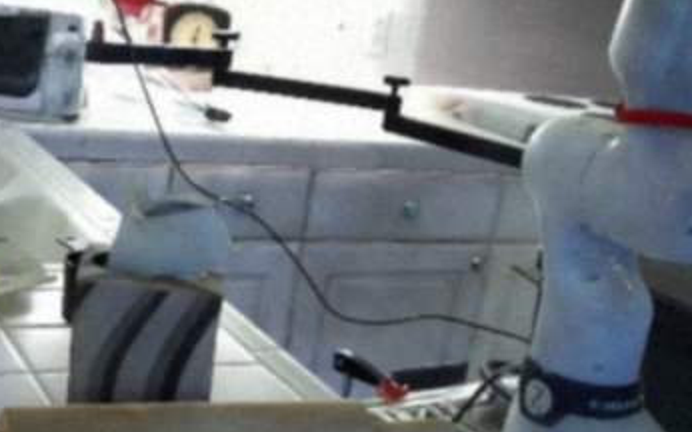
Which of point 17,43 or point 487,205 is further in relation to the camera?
point 487,205

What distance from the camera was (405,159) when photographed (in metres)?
2.450

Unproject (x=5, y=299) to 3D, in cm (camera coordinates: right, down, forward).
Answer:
(-34.5, 8.4, 118.5)

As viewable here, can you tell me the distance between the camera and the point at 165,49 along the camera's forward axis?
1.638 metres

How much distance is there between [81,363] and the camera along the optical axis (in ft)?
2.871

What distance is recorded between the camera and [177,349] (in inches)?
34.66

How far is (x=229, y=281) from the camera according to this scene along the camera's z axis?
92.74 inches

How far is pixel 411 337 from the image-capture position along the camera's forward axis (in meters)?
2.608

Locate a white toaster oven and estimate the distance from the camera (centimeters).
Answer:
(39, 49), 212.2 centimeters

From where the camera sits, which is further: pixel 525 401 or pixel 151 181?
pixel 151 181

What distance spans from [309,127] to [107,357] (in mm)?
1677

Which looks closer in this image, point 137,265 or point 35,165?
point 137,265

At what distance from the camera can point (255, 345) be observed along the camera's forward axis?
3.840 feet

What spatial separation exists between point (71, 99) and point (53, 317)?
1063mm

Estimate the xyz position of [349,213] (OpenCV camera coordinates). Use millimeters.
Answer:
(5, -6, 2442)

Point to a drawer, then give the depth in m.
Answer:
[363, 205], 2.453 m

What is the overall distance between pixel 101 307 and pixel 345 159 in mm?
1534

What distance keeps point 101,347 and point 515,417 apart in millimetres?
546

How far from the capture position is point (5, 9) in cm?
209.8
